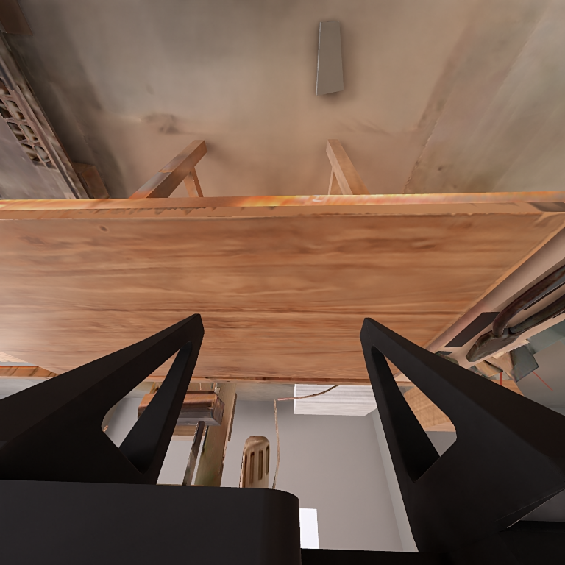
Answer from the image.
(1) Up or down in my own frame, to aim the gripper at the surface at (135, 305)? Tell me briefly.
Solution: Move the gripper down.
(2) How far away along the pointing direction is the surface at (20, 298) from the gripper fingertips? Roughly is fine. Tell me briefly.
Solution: Around 8 centimeters forward.
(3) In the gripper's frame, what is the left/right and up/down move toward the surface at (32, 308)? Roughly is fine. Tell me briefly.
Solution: Shift 28 centimeters left and 6 centimeters down.
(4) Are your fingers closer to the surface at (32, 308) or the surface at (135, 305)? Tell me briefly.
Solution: I'd say the surface at (135, 305).
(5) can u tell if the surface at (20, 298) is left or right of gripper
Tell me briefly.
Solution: It's left for the surface at (20, 298).
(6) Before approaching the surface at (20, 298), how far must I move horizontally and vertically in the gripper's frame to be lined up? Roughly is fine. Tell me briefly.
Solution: It's 27 centimeters left and 4 centimeters down.
